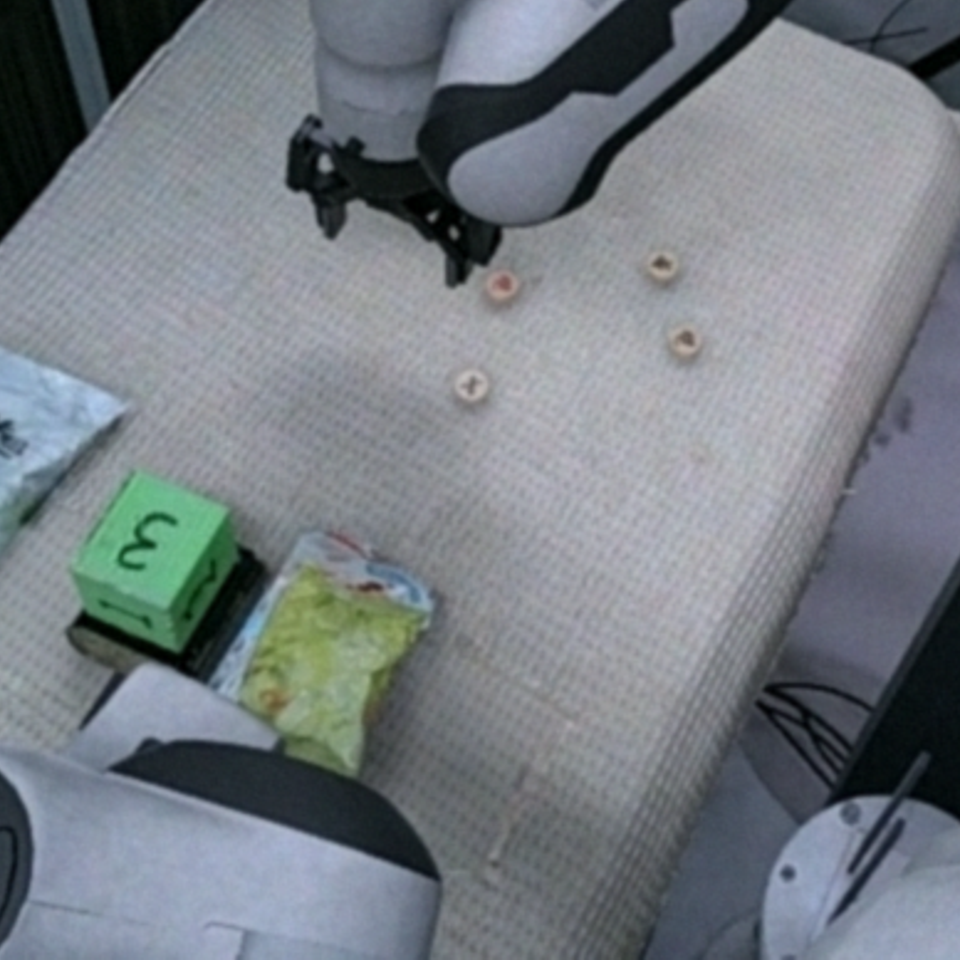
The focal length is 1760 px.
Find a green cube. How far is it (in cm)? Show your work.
Location: (134, 557)
Edge pixels: (114, 625), (193, 495)
Span in pixels = sqrt((193 - 114)^2 + (625 - 495)^2) = 152 px
Actual span ≈ 9.7 cm
Depth = focal length * actual span / span in pixels = 1760 * 9.7 / 152 = 112.3 cm
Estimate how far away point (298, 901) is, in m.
0.514
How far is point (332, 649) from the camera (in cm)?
106.3
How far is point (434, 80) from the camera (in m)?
1.019
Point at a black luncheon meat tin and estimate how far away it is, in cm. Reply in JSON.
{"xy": [214, 637], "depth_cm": 110.0}
